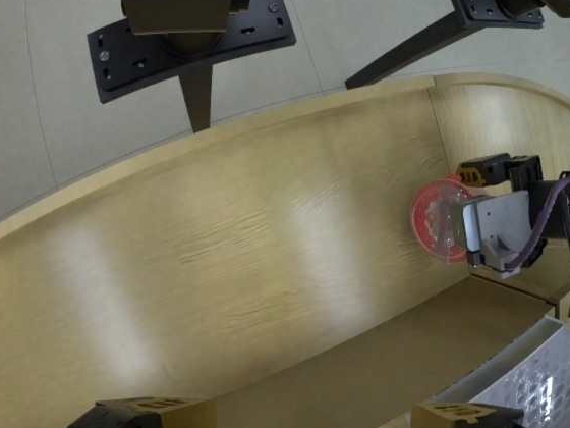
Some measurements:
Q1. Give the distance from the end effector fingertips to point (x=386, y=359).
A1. About 7.7 in straight-line.

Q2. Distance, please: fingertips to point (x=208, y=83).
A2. About 16.9 in straight-line.

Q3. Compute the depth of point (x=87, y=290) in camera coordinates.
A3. 11.1 in, roughly.

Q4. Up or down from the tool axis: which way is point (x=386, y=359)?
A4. The gripper should go down.

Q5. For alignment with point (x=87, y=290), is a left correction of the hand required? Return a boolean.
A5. True

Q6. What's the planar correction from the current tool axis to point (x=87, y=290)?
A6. You'd move 9.3 in left and 1.4 in up.

